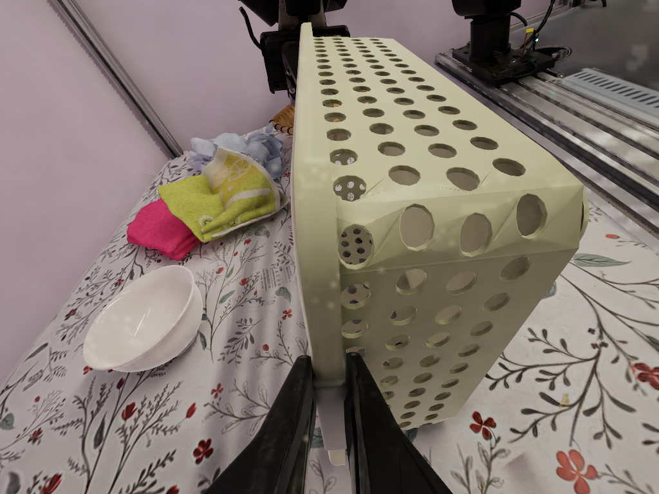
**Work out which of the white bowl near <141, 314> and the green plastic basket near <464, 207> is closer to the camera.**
The closer one is the green plastic basket.

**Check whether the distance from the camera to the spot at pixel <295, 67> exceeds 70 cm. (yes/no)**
no

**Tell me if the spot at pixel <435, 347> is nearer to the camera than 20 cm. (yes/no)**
yes

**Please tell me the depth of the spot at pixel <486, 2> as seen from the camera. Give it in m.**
I'd estimate 0.463 m.

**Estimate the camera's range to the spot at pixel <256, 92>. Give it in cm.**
Around 76.5 cm.

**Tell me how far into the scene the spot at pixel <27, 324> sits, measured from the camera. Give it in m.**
The spot at pixel <27, 324> sits about 0.431 m away.

